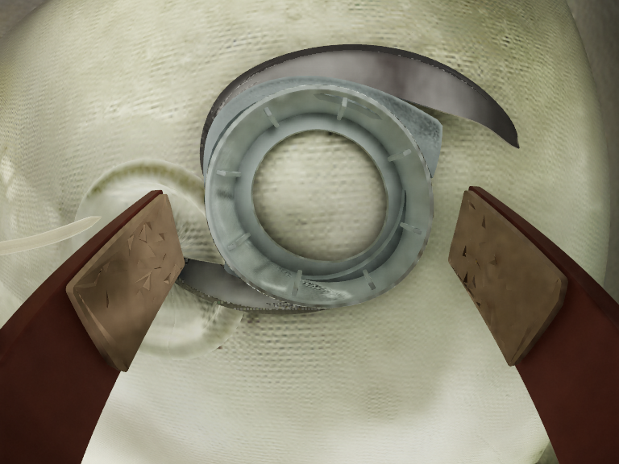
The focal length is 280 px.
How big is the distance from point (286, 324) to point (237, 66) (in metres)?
0.100

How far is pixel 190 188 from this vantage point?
9.8 cm

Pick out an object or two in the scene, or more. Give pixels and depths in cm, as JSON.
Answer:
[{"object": "long thin beige strip", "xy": [42, 238], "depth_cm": 6.8}, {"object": "grey food processor blade", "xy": [279, 89], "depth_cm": 7.0}]

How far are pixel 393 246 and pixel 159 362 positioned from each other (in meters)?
0.115

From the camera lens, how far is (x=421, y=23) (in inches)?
3.45

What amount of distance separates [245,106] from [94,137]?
0.266 feet

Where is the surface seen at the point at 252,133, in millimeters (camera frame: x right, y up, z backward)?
(-18, 30, -83)

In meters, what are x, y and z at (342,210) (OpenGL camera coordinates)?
(0.011, 0.007, -0.099)

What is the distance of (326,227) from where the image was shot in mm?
100

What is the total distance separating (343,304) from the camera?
0.079 m

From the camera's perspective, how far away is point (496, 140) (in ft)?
0.309

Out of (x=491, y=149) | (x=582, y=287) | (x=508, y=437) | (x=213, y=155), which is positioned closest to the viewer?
(x=582, y=287)

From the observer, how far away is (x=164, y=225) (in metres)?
0.065

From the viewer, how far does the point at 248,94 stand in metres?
0.070

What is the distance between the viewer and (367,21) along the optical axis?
0.088 metres

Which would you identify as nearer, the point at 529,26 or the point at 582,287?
the point at 582,287

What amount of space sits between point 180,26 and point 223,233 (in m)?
0.091

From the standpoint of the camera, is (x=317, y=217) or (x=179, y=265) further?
(x=317, y=217)
